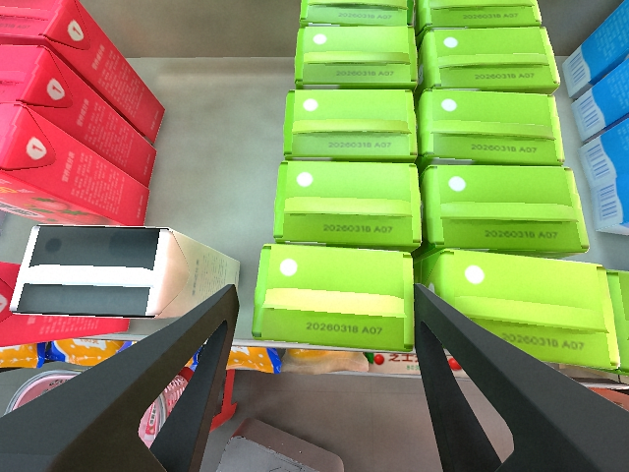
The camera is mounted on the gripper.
Estimate the distance between the camera and the green drink carton seen at (295, 284).
[1] 11.1cm
[2] 5.6cm
[3] 43.4cm
[4] 22.0cm
[1] 11.1cm
Say which is nearer to the lens: the red carton seen at (38, 71) or point (406, 220).
[1] the red carton seen at (38, 71)
[2] point (406, 220)
[2] point (406, 220)
Hey, which is nearer the camera, the milk carton seen at (138, 260) or point (213, 87)?
[1] point (213, 87)
[2] the milk carton seen at (138, 260)
[2] the milk carton seen at (138, 260)
